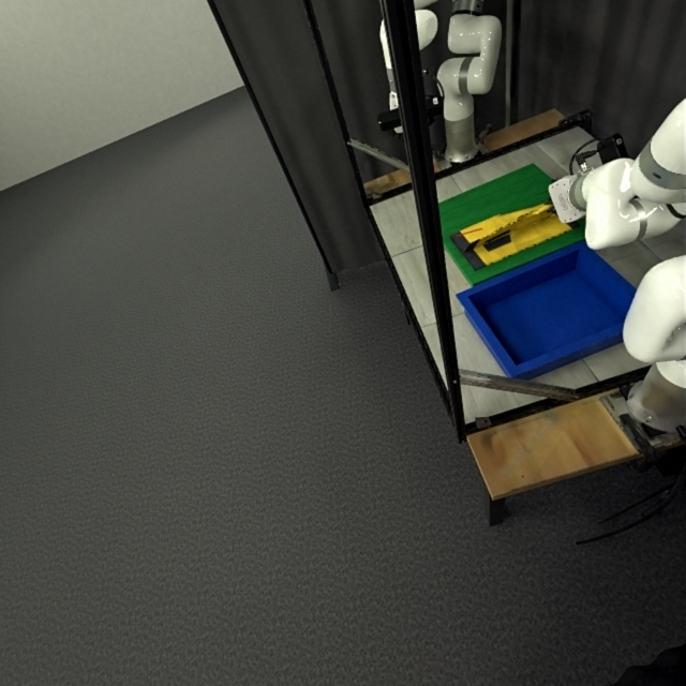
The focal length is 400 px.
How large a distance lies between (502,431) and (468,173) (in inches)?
37.99

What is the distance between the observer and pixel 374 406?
1.916 metres

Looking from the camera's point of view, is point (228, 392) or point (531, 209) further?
point (228, 392)

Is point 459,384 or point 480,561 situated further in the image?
point 480,561

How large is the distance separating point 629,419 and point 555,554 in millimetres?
845

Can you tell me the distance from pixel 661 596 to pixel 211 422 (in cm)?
194.0

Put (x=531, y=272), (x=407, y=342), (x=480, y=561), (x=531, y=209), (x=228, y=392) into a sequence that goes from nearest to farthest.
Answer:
(x=531, y=272)
(x=531, y=209)
(x=480, y=561)
(x=407, y=342)
(x=228, y=392)

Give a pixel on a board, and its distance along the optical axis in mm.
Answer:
[521, 188], 1203 mm

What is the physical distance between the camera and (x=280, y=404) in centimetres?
207.8

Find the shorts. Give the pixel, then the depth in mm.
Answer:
[525,233], 1093 mm

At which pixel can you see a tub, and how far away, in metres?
[555, 329], 0.988 metres

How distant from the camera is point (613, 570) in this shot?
1.326 m

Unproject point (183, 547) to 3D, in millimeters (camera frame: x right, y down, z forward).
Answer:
(-708, 908, 1795)

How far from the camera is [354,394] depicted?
1.984 m

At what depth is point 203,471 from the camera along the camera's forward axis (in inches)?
78.24

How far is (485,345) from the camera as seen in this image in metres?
1.024

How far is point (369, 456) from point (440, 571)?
1.698 ft

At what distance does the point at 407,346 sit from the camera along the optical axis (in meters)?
2.054

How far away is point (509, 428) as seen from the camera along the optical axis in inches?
35.17

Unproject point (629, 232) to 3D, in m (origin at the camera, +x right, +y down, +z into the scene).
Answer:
(0.520, -0.201, 0.733)
